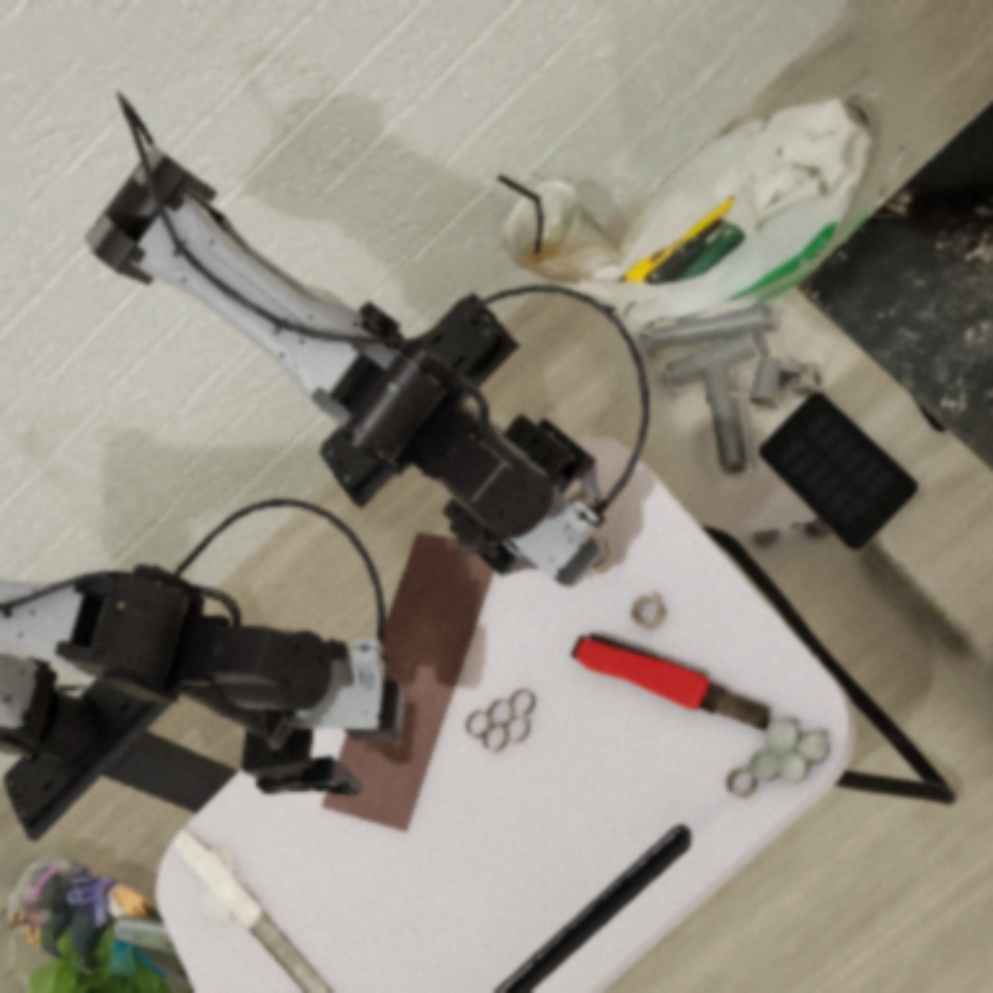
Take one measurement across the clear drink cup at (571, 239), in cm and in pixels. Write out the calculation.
Actual size ≈ 12.5 cm
Endpoints: (512, 210), (620, 264)
Apparent size = √((620 - 512)² + (264 - 210)²) = 121 px
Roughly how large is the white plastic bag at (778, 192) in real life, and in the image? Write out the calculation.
Actual size ≈ 28.3 cm
Endpoints: (618, 273), (871, 146)
Apparent size = √((871 - 618)² + (273 - 146)²) = 283 px
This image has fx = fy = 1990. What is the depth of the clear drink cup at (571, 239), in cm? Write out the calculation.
Distance = focal length · actual size / apparent size = 1990 · 12.5 / 121 = 205.6 cm
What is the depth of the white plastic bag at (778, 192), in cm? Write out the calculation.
Distance = focal length · actual size / apparent size = 1990 · 28.3 / 283 = 199.0 cm
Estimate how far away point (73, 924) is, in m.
2.107
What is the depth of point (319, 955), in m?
1.668
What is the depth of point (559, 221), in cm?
199.0
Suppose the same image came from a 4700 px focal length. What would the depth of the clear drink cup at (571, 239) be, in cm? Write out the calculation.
Distance = focal length · actual size / apparent size = 4700 · 12.5 / 121 = 485.5 cm
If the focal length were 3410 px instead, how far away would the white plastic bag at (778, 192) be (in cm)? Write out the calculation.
Distance = focal length · actual size / apparent size = 3410 · 28.3 / 283 = 341.0 cm
